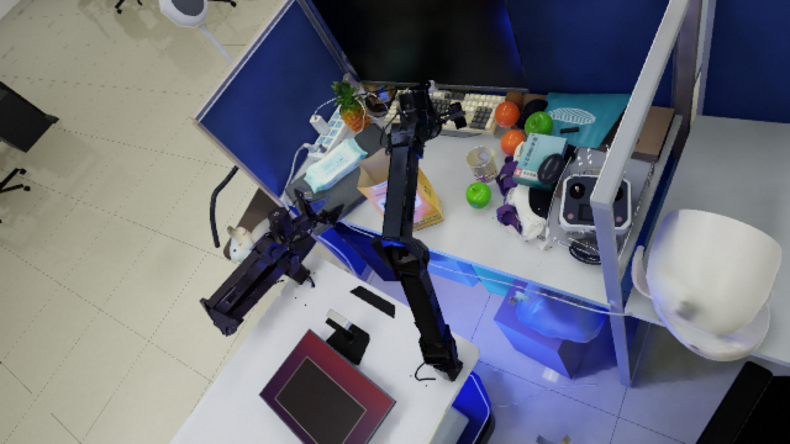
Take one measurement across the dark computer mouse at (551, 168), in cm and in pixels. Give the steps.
Actual size ≈ 8.6 cm
Edge pixels: (539, 181), (562, 157)
Apparent size = √((562 - 539)² + (181 - 157)²) = 33 px
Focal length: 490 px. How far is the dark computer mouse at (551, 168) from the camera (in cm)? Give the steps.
Distance from the camera = focal length · actual size / apparent size = 490 · 8.6 / 33 = 127.7 cm
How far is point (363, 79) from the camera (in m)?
1.693
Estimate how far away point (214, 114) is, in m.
1.540
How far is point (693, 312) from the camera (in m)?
0.852
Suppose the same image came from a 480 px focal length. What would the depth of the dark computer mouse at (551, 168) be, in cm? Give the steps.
Distance from the camera = focal length · actual size / apparent size = 480 · 8.6 / 33 = 125.1 cm
